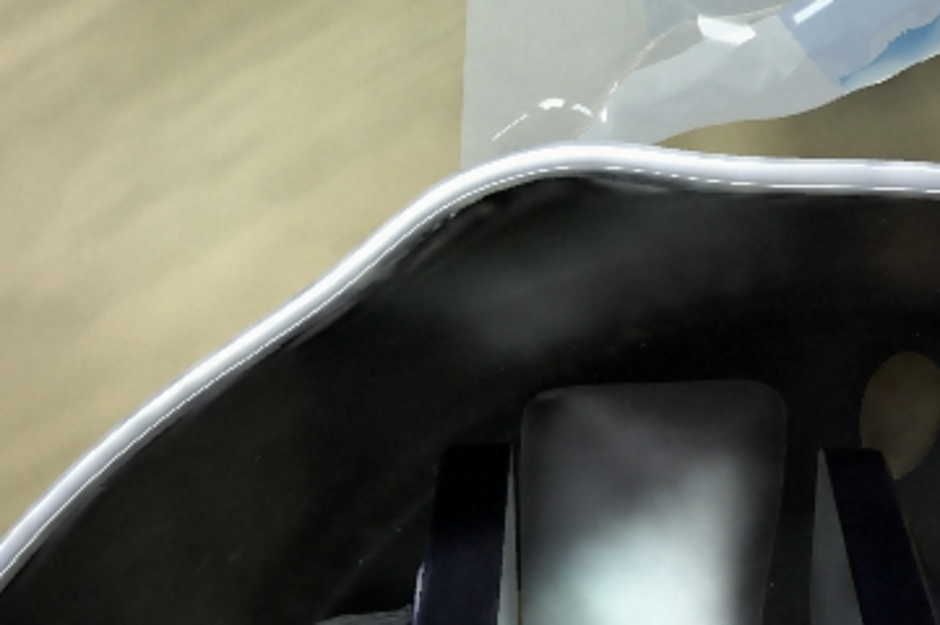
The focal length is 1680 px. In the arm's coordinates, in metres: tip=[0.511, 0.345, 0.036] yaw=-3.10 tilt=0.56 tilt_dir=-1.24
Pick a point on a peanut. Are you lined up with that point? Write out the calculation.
Peanut: pixel (894, 399)
Going straight down, the gripper lands at: (680, 518)
Gap right in the picture ≈ 0.025 m
Gap up in the picture ≈ 0.013 m
Picture right, in the arm's axes = (cos(yaw), sin(yaw)) = (cos(-3.10), sin(-3.10)) = (-0.999, -0.042)
Picture up, in the arm's axes = (-sin(yaw), cos(yaw)) = (0.042, -0.999)
Move = gap right · picture right + gap up · picture up = 0.025 · (-0.999, -0.042) + 0.013 · (0.042, -0.999) = (-0.024, -0.014) m
Goal = tip + move = (0.511, 0.345) + (-0.024, -0.014) = (0.487, 0.331) m
Distance to move = √((-0.024)² + (-0.014)²) = 0.028 m
Lined up (within 0.02 m)? 0.028 ≥ 0.02, so no
